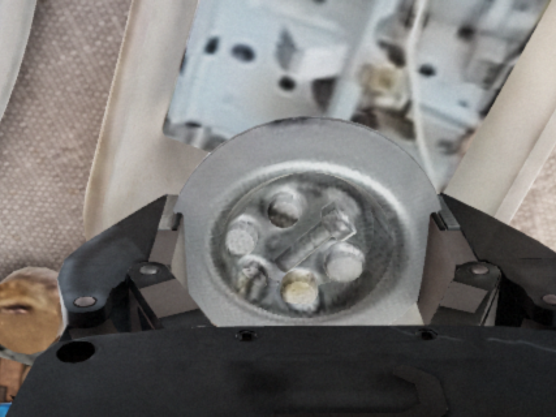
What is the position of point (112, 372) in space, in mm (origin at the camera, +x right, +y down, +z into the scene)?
(-21, 21, 96)

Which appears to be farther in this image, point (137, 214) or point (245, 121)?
point (245, 121)

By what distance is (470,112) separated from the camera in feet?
0.656

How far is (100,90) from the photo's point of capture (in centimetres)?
22.9

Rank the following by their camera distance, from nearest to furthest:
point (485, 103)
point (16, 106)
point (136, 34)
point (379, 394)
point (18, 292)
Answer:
1. point (379, 394)
2. point (136, 34)
3. point (485, 103)
4. point (16, 106)
5. point (18, 292)

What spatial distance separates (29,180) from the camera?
0.246 meters

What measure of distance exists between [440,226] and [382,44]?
0.050 metres

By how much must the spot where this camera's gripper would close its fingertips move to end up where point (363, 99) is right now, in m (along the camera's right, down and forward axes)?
(0.016, -0.037, 0.003)

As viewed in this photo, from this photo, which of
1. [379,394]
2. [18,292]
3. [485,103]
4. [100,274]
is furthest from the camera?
[18,292]

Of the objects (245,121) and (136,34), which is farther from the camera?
(245,121)

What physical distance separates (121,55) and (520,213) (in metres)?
0.144

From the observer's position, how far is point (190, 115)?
7.91 inches

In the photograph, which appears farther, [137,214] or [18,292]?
[18,292]

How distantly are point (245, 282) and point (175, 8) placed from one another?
7.1 cm

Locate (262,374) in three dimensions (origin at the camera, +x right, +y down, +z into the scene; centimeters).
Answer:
(-0.2, 2.1, 9.6)

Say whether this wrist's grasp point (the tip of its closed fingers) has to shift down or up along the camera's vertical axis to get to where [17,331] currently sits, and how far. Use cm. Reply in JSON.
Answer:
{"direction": "down", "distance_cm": 3.4}

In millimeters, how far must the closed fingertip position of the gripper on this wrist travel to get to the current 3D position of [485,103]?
60

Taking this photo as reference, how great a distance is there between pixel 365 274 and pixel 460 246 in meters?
0.034

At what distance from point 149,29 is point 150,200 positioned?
0.220 feet

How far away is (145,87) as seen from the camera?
0.191 meters

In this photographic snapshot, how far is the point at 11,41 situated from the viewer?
0.207 metres

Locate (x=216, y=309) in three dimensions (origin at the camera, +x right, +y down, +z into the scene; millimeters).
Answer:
(-15, 25, 189)

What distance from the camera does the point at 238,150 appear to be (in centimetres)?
16.8

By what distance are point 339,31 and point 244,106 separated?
32 millimetres

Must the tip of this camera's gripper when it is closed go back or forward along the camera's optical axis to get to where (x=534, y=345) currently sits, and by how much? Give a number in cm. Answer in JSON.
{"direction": "back", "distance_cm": 9.4}

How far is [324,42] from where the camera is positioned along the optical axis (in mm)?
189

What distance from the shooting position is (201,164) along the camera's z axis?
17.1 centimetres
